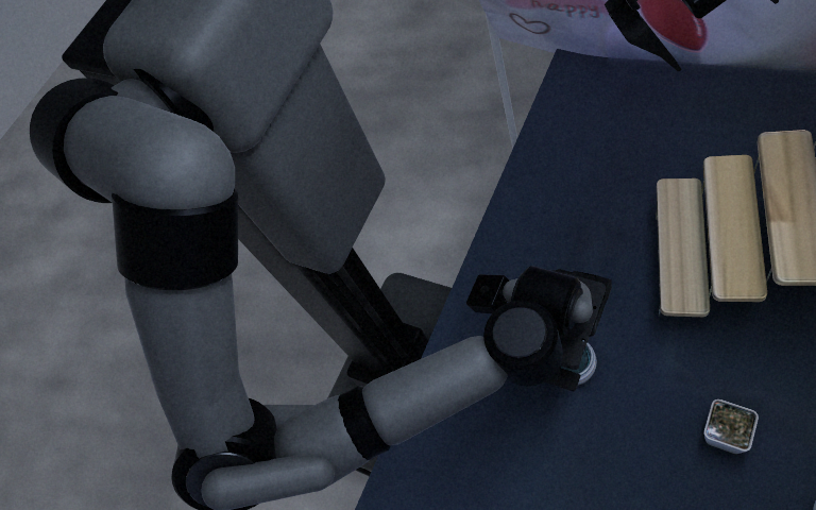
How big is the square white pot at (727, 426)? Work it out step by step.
Physical span ≈ 5.3 cm
Opposite edges: (723, 449), (738, 404)
Apparent span = √((738 − 723)² + (449 − 404)²) = 47 px
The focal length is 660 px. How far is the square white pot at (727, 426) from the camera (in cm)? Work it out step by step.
Distance from the camera = focal length × physical span ÷ apparent span = 660 × 5.3 ÷ 47 = 74.4 cm
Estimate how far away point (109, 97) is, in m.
0.53
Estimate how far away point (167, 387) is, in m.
0.52
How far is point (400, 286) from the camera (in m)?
1.65
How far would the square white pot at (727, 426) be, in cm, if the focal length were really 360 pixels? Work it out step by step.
Distance from the camera = focal length × physical span ÷ apparent span = 360 × 5.3 ÷ 47 = 40.6 cm
